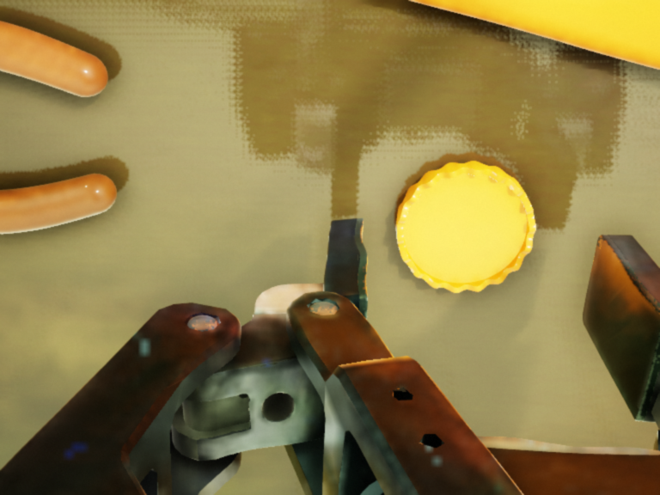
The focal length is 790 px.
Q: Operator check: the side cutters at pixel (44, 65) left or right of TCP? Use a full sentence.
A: The side of the gripper that the side cutters at pixel (44, 65) is on is the left.
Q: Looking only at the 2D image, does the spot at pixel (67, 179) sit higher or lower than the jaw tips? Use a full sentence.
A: The spot at pixel (67, 179) is higher in the 2D image.
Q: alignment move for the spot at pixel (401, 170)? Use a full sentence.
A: For a straight-on approach to the spot at pixel (401, 170), shift the end effector 15 mm to the left and 15 mm up.
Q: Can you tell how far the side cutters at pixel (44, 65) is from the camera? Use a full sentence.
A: The depth of the side cutters at pixel (44, 65) is 163 mm.
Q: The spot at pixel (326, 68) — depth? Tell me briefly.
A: The depth of the spot at pixel (326, 68) is 172 mm.
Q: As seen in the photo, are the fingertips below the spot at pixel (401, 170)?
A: Yes.
